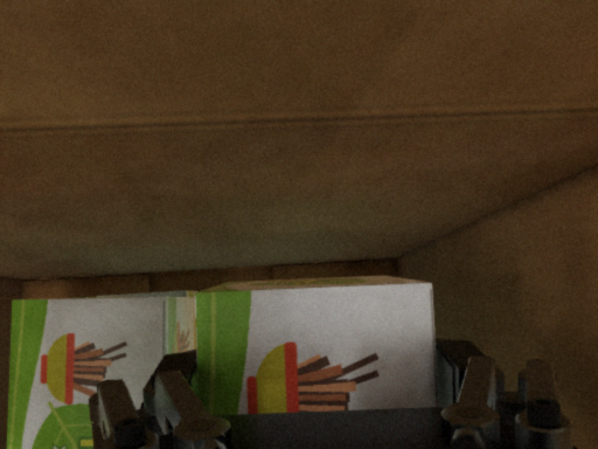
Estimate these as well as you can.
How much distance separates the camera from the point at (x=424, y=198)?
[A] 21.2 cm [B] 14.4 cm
A

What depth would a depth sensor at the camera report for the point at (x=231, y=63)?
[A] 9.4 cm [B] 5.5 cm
A

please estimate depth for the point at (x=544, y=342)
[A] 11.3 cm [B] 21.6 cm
B

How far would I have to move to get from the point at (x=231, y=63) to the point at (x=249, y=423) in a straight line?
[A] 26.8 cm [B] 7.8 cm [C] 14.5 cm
B

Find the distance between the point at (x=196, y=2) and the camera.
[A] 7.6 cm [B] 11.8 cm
A

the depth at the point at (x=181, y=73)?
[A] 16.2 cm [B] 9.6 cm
B

